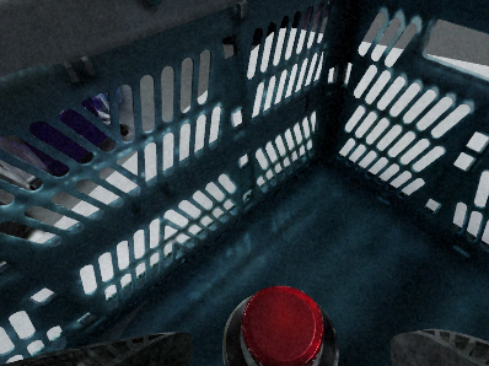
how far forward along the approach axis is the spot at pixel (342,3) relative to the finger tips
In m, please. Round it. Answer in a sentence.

In the gripper's forward direction, the gap from the tips to the spot at pixel (342,3) measures 0.14 m.

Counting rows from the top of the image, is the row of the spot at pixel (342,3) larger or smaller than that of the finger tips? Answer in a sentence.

The row number is smaller for the spot at pixel (342,3).

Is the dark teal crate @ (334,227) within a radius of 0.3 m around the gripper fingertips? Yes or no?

yes

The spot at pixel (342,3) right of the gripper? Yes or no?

yes

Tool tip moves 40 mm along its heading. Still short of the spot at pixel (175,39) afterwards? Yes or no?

yes

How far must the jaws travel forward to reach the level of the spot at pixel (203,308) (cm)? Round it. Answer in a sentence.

The approach depth from the fingertips to the spot at pixel (203,308) is about 17 cm.

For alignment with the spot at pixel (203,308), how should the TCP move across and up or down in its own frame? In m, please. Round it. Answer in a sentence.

The alignment correction needed for the spot at pixel (203,308) in the tool frame is 0.07 m left and 0.05 m down.

